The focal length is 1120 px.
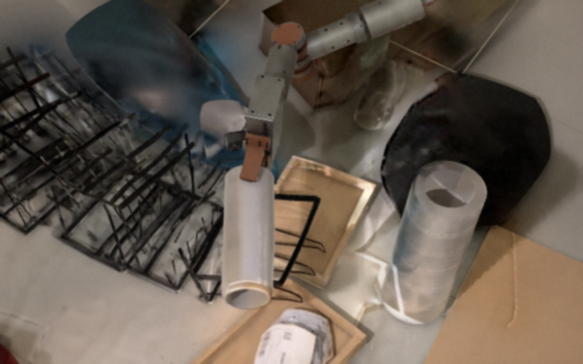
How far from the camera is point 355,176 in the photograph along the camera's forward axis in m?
2.088

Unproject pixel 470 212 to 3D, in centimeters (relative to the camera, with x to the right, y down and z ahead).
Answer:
(27.3, 4.6, 170.1)

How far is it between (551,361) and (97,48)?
1.016 metres

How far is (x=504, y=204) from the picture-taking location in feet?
6.738

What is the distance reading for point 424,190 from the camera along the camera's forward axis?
172.0 centimetres

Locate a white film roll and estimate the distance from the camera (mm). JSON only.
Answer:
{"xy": [252, 217], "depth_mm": 1675}

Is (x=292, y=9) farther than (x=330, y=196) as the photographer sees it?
Yes

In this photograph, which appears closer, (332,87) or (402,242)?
(402,242)

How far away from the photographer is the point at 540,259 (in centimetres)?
203.2

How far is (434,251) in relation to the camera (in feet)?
5.798

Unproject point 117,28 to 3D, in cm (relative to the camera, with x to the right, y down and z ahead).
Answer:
(-33.9, -29.8, 216.8)

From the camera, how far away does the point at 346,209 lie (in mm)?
2054

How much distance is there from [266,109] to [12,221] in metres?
0.555

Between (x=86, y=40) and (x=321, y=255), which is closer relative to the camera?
(x=321, y=255)

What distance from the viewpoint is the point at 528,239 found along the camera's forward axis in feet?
6.755

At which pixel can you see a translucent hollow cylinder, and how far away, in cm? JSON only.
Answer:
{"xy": [474, 192], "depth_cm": 173.4}

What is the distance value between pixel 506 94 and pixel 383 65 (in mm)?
254

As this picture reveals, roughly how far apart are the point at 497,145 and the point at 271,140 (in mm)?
539

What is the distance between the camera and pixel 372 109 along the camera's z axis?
7.104ft
